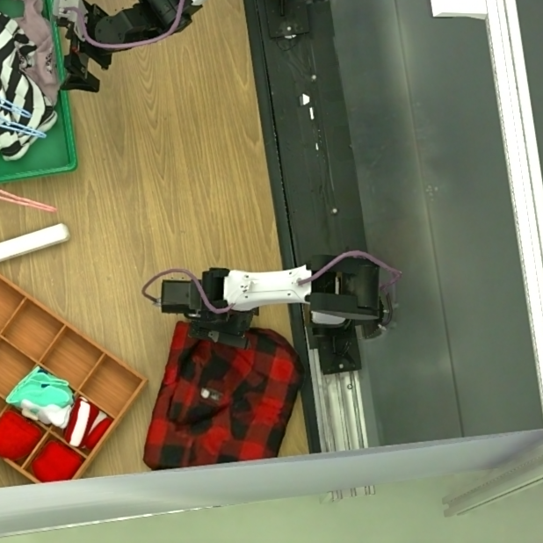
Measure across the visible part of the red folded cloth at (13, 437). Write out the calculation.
Real span ≈ 8.3 cm
Edges: (0, 457), (27, 419)
Span in pixels = √((27 − 0)² + (457 − 419)²) = 47 px
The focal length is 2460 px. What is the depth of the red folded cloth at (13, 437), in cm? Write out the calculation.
Distance from the camera = focal length × real span ÷ span in pixels = 2460 × 8.3 ÷ 47 = 434.4 cm
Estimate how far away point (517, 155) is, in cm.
333.1
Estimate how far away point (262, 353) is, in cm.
429.8
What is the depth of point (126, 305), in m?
4.330
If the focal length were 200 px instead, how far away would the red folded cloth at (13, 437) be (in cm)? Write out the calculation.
Distance from the camera = focal length × real span ÷ span in pixels = 200 × 8.3 ÷ 47 = 35.3 cm
